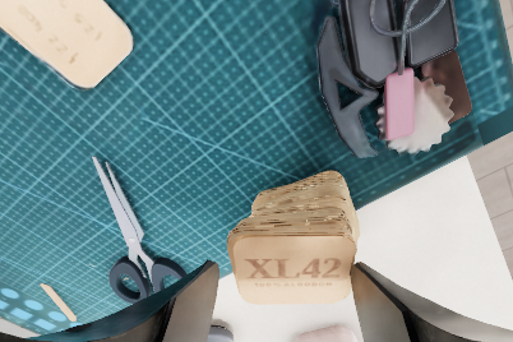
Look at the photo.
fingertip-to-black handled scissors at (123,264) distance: 14.5 cm
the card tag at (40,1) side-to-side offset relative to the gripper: left by 10.6 cm
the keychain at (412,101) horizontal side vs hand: right
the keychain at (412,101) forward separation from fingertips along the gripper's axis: 5.0 cm
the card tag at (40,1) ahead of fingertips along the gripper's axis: 6.7 cm
